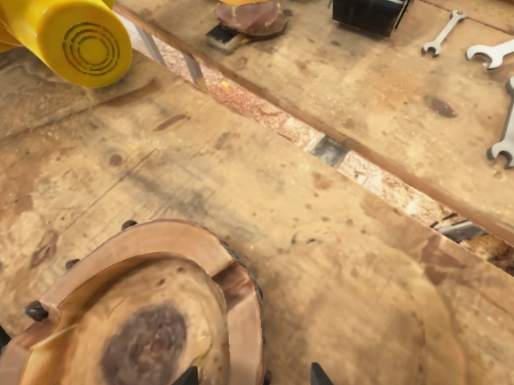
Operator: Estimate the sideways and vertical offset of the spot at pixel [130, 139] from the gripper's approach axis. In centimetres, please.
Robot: It's 14.9cm to the left and 13.4cm up in the gripper's frame.
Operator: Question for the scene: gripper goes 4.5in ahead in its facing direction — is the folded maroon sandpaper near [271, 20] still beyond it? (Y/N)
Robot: Y
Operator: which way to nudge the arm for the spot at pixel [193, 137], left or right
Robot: Left, I think.
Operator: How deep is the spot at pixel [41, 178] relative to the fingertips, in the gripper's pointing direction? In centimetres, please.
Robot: 12.3cm.
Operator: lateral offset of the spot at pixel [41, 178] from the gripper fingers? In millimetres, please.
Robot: Roughly 228mm to the left.
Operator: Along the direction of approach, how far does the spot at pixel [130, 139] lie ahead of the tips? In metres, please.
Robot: Around 0.145m to go.
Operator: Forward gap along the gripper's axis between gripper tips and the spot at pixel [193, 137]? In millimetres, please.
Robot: 146mm ahead.
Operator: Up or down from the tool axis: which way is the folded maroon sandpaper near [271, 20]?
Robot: The gripper should go up.
